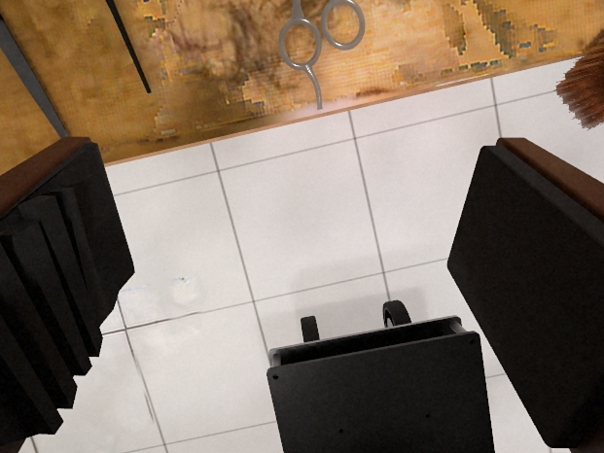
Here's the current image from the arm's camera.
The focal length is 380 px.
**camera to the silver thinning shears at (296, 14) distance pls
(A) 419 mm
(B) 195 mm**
B

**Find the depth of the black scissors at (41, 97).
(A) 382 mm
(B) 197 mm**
B

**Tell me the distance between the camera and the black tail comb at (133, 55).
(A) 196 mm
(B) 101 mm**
A

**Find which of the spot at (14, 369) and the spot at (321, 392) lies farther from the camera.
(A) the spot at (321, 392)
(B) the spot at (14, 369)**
A

